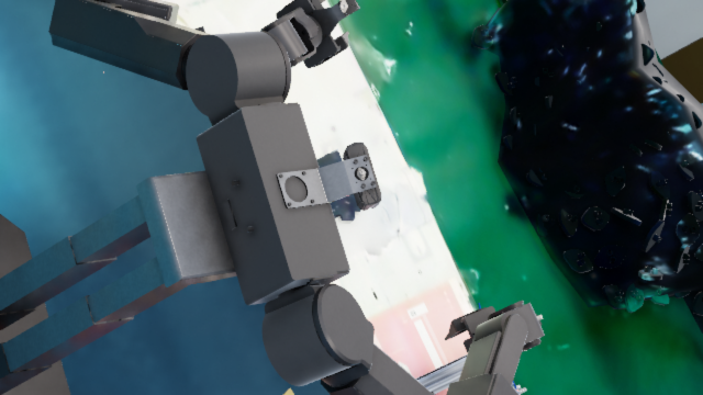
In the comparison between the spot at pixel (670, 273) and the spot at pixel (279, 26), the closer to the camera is the spot at pixel (279, 26).
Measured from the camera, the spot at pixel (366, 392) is 12.7 feet away.
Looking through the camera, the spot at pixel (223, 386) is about 17.0 feet away.
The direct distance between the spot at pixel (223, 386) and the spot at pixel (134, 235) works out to 4.2 feet.
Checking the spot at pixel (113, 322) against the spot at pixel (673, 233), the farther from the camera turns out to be the spot at pixel (673, 233).
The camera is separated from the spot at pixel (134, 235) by 12.9 feet.
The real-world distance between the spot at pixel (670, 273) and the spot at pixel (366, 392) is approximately 3.9 feet.
